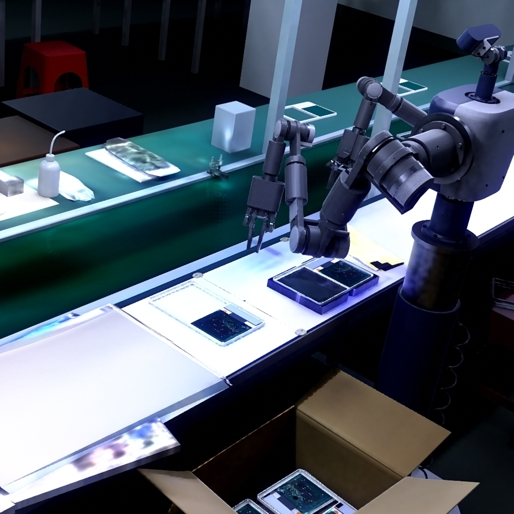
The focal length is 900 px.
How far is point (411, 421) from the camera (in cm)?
234.1
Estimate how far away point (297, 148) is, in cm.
240.6
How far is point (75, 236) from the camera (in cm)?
262.2
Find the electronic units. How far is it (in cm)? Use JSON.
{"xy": [341, 507], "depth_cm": 226.4}
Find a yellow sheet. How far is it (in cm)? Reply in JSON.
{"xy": [363, 253], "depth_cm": 276.1}
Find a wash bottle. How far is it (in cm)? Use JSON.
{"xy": [48, 179], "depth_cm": 276.7}
